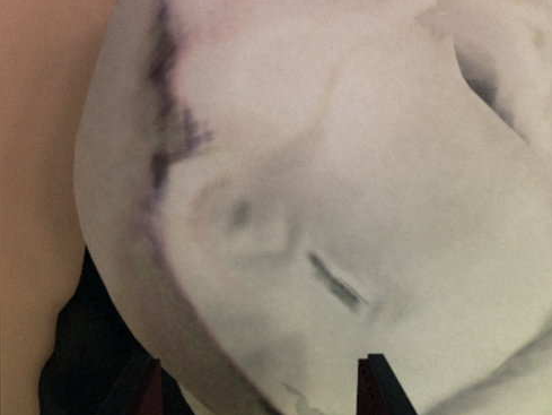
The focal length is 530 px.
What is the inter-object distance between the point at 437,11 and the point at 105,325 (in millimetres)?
223

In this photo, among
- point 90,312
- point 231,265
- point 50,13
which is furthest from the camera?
point 50,13

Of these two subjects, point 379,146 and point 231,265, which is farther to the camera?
point 379,146

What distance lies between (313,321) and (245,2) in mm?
124

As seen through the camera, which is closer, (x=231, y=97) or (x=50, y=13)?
(x=231, y=97)

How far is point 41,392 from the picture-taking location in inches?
11.53

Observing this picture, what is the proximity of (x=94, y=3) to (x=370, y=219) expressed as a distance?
8.66 inches

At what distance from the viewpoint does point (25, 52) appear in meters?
0.308

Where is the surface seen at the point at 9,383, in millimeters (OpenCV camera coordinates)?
(-152, 100, 299)

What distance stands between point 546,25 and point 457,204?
92 millimetres

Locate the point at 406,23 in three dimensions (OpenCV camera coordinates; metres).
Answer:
(0.052, -0.073, 0.211)

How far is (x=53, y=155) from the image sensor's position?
30.5 cm

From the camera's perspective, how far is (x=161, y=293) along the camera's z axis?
0.624ft

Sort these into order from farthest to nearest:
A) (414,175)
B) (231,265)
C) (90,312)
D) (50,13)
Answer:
(50,13), (90,312), (414,175), (231,265)

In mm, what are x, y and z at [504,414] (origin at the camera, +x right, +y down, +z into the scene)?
(89, 80, 207)

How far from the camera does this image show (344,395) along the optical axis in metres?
0.197

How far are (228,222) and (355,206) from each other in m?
0.049

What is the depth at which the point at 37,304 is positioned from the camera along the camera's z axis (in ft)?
0.989

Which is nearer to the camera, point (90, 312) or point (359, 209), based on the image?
point (359, 209)

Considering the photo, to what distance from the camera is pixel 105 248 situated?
201 mm

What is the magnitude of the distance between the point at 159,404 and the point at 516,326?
0.456ft

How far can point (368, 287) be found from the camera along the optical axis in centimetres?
19.5

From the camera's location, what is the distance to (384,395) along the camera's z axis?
0.134m
